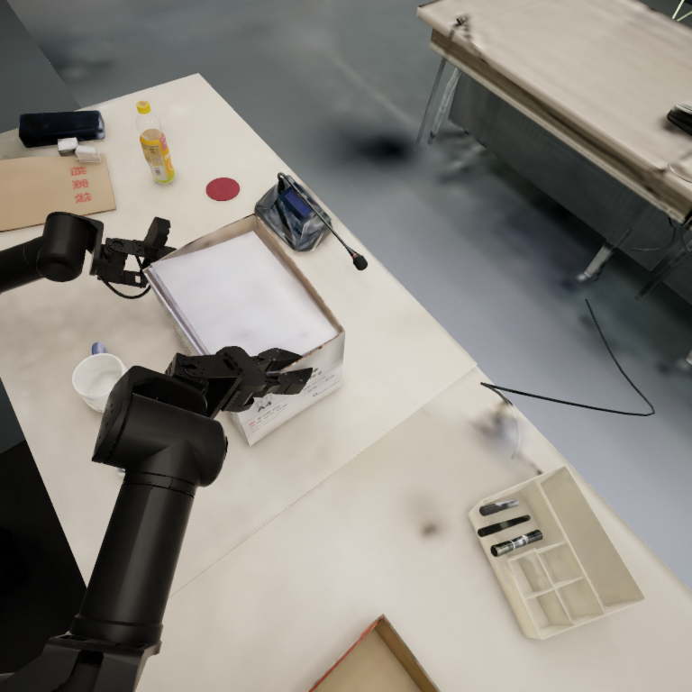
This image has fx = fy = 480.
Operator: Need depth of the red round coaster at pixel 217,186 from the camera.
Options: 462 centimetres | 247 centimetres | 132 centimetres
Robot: 132 centimetres
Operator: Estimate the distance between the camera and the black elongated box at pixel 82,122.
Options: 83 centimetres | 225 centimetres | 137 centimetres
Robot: 137 centimetres
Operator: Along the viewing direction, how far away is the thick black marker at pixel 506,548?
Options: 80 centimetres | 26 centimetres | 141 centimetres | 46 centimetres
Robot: 80 centimetres
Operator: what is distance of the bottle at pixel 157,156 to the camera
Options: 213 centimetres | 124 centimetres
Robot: 124 centimetres
